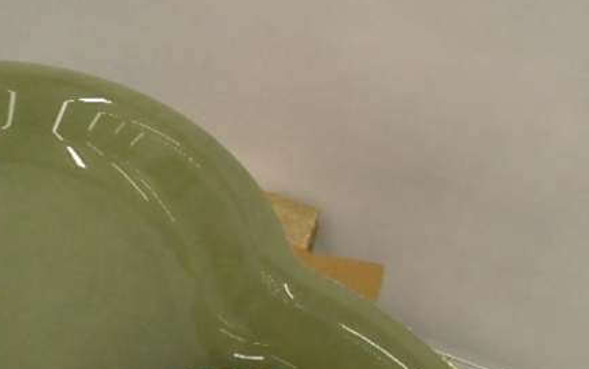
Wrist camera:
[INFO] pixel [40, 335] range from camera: 14.2 centimeters
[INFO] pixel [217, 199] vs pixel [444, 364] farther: pixel [217, 199]
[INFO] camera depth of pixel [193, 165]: 16.3 centimeters
